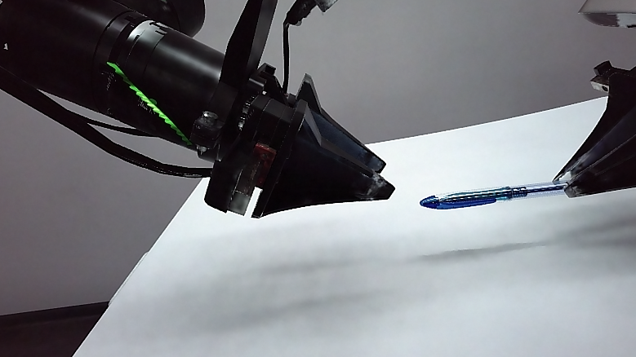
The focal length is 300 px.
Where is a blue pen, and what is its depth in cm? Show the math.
Pixel: (519, 194)
Opposite edges: (512, 193), (566, 187)
Apparent span = sqrt((566 - 512)**2 + (193 - 187)**2) = 54 px
Physical span ~ 3.8 cm
Distance from the camera = focal length * physical span / apparent span = 300 * 3.8 / 54 = 21.1 cm
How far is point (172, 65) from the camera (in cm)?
14.4
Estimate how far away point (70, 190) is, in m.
0.917
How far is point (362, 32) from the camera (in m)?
0.709
